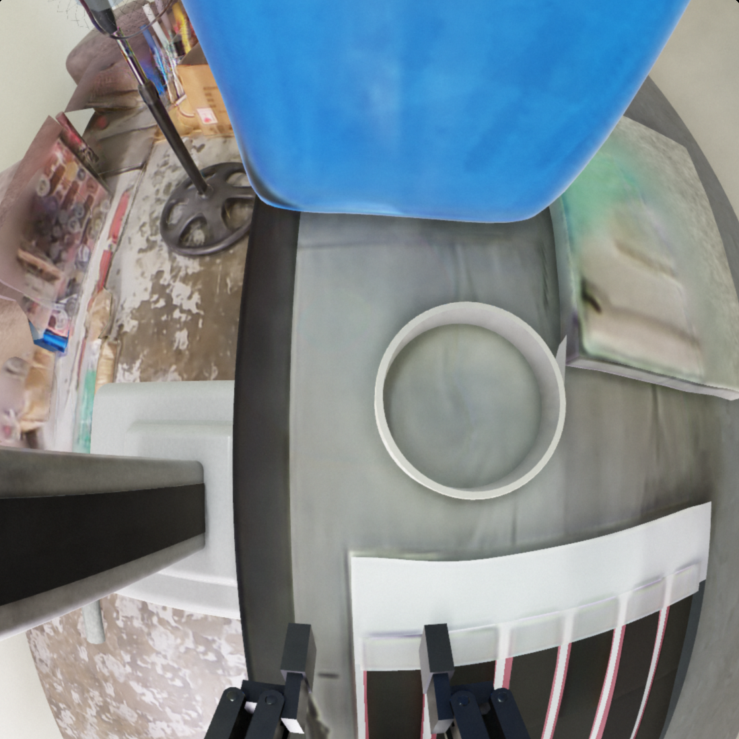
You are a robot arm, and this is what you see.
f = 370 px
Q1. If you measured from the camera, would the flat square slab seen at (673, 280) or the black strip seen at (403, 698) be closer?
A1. The black strip

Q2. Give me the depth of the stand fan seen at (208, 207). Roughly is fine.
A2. 43 inches

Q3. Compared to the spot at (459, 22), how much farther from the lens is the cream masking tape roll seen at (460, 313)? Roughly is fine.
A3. 4 inches

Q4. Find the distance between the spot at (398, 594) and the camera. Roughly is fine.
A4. 5 inches

